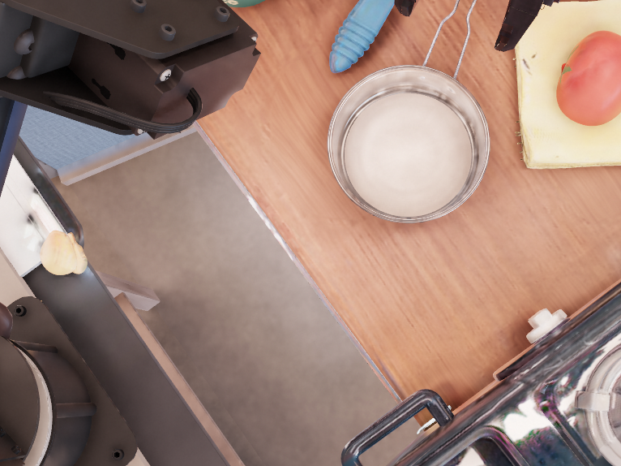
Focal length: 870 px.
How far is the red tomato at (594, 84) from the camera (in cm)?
51.1
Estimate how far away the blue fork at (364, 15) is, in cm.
53.7
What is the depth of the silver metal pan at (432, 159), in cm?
53.3
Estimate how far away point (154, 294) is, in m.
1.27
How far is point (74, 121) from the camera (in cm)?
115.5
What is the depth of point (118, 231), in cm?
130.0
